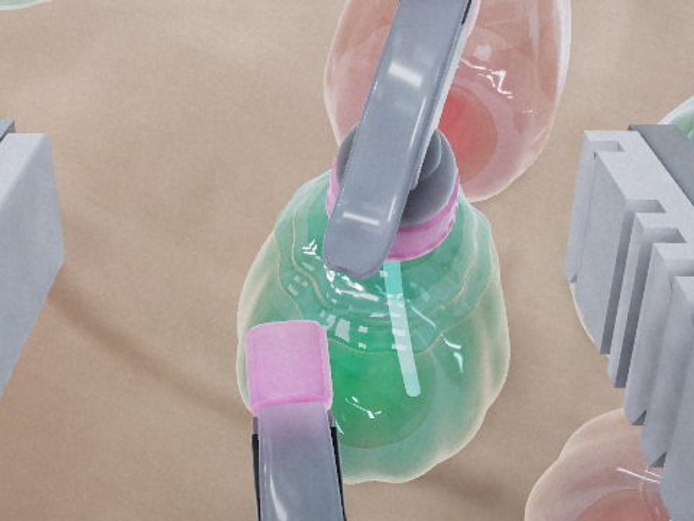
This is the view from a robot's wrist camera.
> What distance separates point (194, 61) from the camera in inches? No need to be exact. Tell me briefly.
17 inches, roughly.
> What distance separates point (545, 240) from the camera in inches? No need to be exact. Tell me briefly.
15 inches, roughly.
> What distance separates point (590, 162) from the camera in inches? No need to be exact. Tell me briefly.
3 inches, roughly.
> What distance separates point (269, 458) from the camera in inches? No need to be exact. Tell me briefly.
6 inches, roughly.
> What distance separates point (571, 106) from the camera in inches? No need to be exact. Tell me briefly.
16 inches, roughly.
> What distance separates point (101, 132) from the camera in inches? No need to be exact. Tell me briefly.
16 inches, roughly.
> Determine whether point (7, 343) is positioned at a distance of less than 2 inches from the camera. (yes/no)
no
